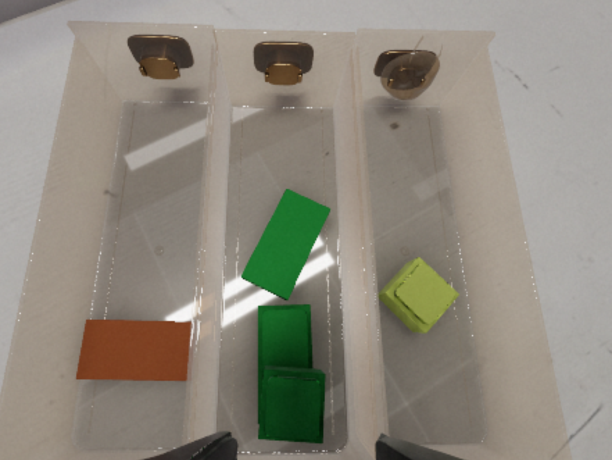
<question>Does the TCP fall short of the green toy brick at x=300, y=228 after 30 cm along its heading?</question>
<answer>No</answer>
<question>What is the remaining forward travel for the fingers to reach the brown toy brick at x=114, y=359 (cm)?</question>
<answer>9</answer>
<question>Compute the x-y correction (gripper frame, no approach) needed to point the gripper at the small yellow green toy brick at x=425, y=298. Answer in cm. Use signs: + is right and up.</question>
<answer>8, -2</answer>
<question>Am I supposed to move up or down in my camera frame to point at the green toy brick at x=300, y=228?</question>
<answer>up</answer>
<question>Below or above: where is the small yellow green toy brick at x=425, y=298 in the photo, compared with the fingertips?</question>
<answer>Above</answer>
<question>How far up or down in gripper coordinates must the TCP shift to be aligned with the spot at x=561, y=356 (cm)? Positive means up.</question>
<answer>-6</answer>
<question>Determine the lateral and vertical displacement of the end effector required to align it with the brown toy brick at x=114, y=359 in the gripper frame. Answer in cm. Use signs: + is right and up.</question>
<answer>-10, -5</answer>
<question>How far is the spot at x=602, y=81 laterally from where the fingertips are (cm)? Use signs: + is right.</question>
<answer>25</answer>
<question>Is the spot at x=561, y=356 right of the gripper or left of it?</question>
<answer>right</answer>
